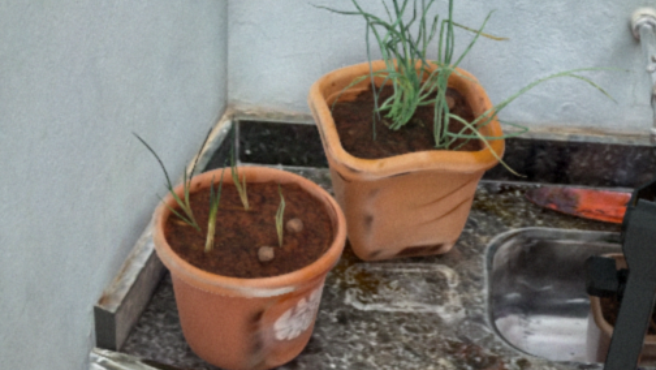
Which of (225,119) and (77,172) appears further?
(225,119)

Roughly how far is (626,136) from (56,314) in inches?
38.83

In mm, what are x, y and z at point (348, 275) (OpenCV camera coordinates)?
(30, 133, 2714)

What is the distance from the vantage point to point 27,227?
222.4 cm

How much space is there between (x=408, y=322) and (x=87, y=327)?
0.462 metres

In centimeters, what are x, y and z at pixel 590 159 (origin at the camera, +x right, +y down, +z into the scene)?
(41.0, -4.0, 287.9)

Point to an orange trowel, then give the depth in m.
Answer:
[607, 207], 2.865 m

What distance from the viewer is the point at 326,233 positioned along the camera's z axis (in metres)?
2.504

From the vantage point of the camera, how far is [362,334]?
102.86 inches

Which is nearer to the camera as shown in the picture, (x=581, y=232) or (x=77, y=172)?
(x=77, y=172)

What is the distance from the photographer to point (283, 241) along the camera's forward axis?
8.149 feet

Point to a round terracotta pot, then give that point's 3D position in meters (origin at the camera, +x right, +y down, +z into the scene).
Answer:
(216, 312), at (-0.148, 0.169, 2.452)

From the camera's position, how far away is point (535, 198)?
2.865m

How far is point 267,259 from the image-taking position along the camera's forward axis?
2447mm

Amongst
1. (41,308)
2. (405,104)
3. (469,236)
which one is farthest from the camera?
(469,236)

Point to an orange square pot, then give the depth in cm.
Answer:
(419, 185), 262.3 cm

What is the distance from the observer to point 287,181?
2578 millimetres

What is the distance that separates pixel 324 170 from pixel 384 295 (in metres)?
0.311

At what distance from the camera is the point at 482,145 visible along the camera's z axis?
2.671 metres

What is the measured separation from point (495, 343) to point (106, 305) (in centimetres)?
55.2
